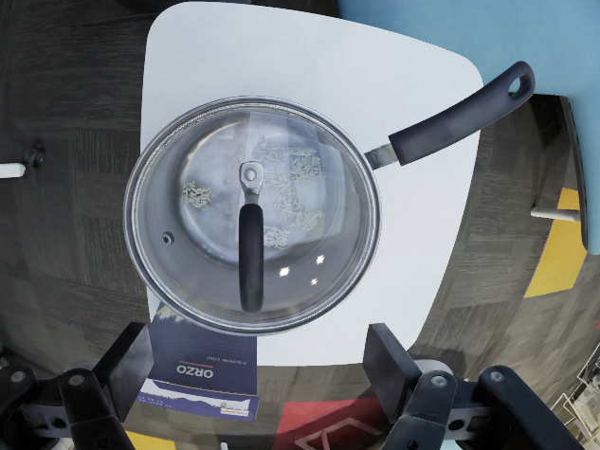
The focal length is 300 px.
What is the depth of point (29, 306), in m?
1.098
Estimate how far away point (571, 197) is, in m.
0.940
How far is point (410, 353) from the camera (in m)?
1.145
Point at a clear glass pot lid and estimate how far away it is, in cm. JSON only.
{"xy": [212, 216], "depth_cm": 17.8}
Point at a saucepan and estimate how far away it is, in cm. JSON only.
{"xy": [468, 119], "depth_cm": 15.6}
